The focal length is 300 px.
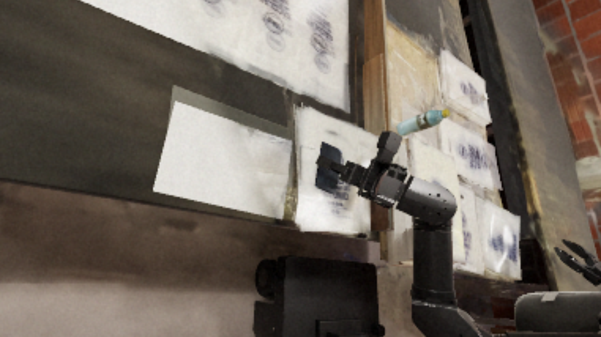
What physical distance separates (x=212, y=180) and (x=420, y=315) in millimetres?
509

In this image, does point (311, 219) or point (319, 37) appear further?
point (319, 37)

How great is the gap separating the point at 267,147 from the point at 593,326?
0.790m

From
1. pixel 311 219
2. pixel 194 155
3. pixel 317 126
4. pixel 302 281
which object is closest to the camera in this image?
pixel 194 155

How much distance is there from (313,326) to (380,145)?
927 millimetres

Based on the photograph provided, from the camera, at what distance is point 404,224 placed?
979mm

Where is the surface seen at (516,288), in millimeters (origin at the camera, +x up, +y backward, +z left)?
(-698, -1923, -1217)

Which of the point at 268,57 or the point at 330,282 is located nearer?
the point at 268,57

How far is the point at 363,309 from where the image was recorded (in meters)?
1.517

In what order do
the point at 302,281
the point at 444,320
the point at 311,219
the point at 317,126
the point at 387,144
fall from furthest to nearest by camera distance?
the point at 302,281 > the point at 317,126 > the point at 311,219 > the point at 387,144 > the point at 444,320

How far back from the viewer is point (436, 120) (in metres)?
1.087

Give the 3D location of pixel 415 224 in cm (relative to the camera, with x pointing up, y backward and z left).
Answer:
(-12.0, -68.2, -23.5)

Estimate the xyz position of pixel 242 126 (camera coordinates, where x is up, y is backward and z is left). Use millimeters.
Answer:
(109, -780, 161)

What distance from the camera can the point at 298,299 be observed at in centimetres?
130.1

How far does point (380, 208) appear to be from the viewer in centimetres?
96.3

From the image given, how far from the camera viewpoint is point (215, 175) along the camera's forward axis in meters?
0.701

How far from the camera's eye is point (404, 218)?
0.984 m

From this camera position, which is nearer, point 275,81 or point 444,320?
point 444,320

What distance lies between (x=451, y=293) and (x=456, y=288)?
1.769 meters

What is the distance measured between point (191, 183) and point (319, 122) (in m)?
0.462

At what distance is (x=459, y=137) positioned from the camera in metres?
1.500

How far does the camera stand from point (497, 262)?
1389mm

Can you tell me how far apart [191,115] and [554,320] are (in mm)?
944
